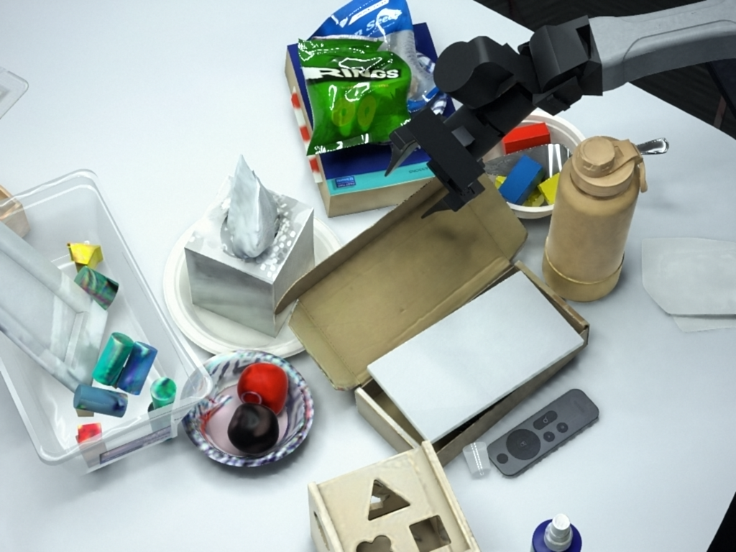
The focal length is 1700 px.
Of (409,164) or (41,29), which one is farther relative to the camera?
(41,29)

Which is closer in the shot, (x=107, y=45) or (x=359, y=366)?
(x=359, y=366)

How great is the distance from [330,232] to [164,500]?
0.39 metres

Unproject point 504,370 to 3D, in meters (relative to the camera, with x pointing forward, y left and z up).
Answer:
(1.935, -0.156, -0.108)

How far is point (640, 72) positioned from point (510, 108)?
5.56 inches

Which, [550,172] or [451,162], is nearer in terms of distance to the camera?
[451,162]

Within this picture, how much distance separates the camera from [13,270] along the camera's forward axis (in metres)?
1.92

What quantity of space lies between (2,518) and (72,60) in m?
0.65

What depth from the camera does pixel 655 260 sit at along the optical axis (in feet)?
6.82

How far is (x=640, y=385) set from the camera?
1.99 m

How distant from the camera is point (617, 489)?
6.316 ft

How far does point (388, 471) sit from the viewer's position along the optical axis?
179.4 cm

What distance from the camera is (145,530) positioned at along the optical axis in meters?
1.90

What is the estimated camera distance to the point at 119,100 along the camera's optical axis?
7.236 feet

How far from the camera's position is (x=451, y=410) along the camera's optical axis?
1901mm

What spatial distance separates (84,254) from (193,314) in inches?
5.93

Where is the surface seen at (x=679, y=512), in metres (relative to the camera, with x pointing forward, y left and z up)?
(1.911, -0.350, -0.265)
